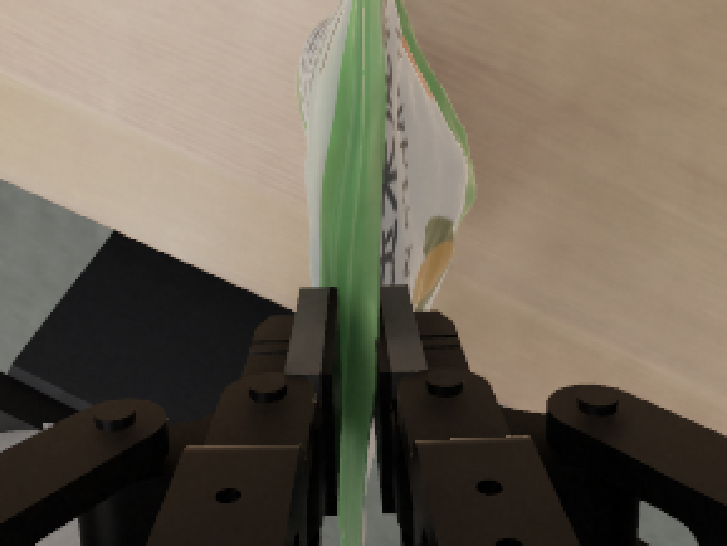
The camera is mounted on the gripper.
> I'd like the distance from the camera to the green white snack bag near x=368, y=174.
0.141 metres
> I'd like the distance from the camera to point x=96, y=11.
0.358 metres
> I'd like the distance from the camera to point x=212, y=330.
0.581 metres
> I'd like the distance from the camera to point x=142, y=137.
0.390 metres
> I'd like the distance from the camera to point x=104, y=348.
0.533 metres
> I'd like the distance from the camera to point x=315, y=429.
0.117 metres
